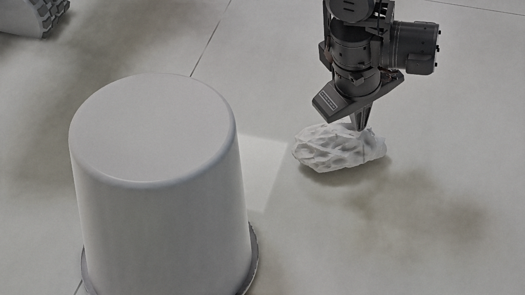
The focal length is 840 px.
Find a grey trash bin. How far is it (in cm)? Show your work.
Position in the image: (183, 228)
Edge pixels: (76, 194), (242, 179)
Apparent span = sqrt((242 - 76)^2 + (194 - 179)^2) = 167 px
Real span: about 18.7 cm
Distance from the camera = focal length * real span / apparent span = 840 * 18.7 / 167 = 94.1 cm
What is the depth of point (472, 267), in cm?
108.1
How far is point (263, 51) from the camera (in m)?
1.40
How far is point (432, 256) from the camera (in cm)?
109.3
